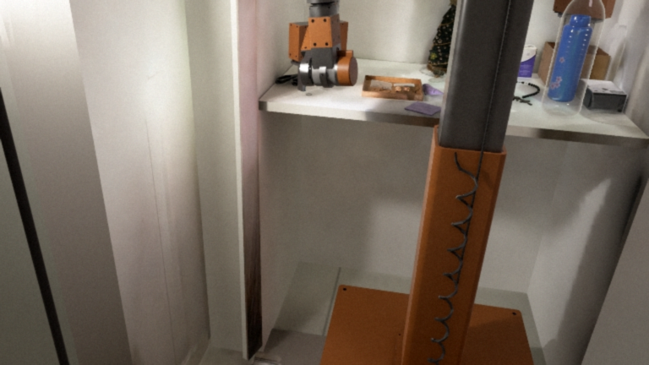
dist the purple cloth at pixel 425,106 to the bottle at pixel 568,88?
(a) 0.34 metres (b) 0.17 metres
(a) 0.34 metres
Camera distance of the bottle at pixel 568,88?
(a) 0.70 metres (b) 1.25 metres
(b) 1.25 metres
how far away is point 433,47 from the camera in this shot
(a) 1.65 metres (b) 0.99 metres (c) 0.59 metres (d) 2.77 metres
(a) 1.65 metres
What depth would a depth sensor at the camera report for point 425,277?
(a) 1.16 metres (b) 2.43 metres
(a) 1.16 metres
